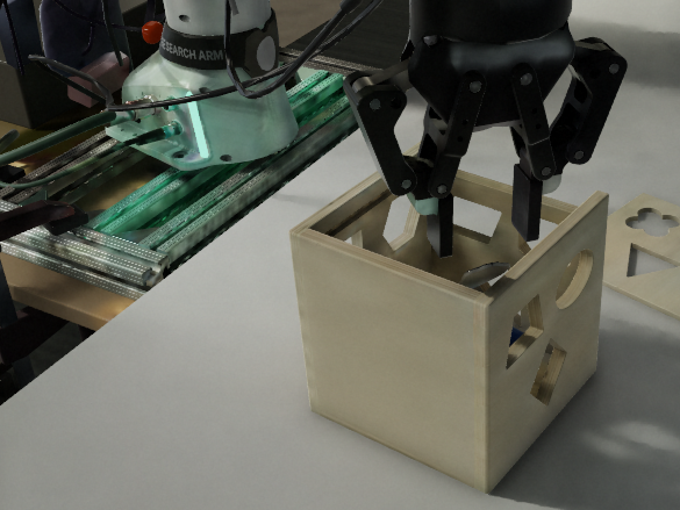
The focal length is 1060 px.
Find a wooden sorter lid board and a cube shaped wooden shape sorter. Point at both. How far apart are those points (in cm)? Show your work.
Wooden sorter lid board: at (664, 294), depth ≈ 79.6 cm
Cube shaped wooden shape sorter: at (484, 401), depth ≈ 59.8 cm
Difference in the image plane ≈ 15.4 cm
Depth difference = 79.6 − 59.8 = 19.8 cm
Total distance = √(difference in the image plane² + depth difference²) = √(15.4² + 19.8²) = 25.1 cm
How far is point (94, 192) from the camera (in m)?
1.204
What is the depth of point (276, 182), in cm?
116.8
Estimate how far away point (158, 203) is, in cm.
111.5
